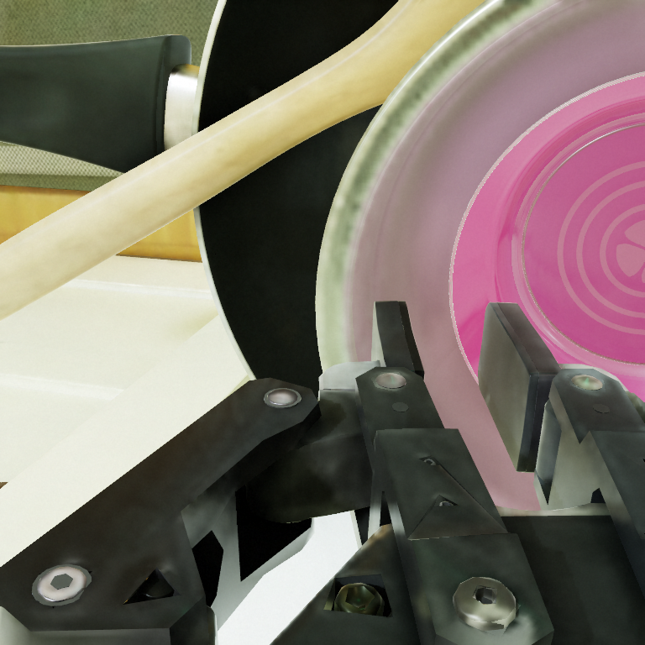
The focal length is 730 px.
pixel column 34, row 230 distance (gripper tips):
14.1cm
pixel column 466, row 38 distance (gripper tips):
6.7cm
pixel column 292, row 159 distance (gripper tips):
11.9cm
